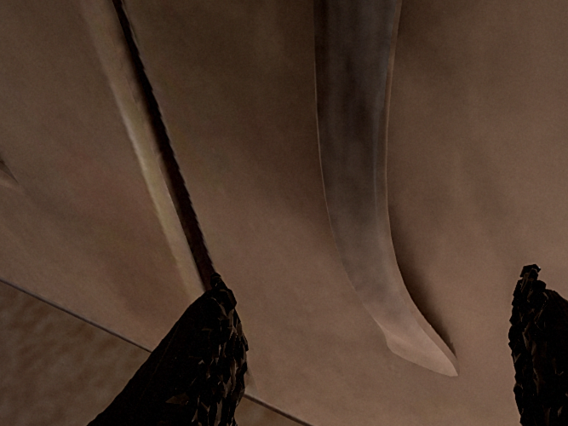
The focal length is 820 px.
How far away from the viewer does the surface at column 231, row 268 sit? around 24.4 centimeters
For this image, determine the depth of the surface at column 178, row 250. around 25.5 centimeters
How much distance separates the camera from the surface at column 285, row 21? around 15.8 centimeters
